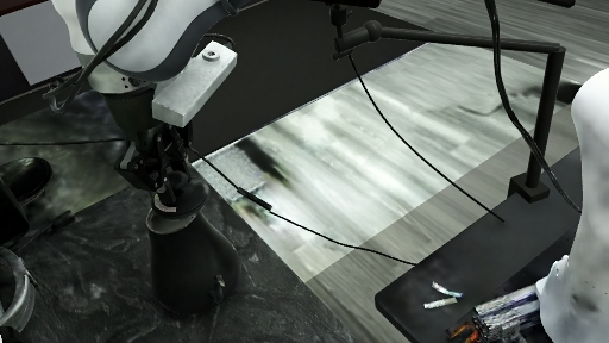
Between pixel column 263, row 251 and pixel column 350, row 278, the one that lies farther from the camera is pixel column 350, row 278.
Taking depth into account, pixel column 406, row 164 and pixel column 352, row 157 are 0.26 m apart.
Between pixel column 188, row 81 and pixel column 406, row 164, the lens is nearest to pixel column 188, row 81.
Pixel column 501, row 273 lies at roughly 0.92 m from the camera.
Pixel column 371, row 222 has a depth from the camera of 2.07 m.
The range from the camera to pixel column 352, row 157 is 2.42 m.
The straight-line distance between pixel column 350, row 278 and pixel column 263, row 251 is 1.05 m.
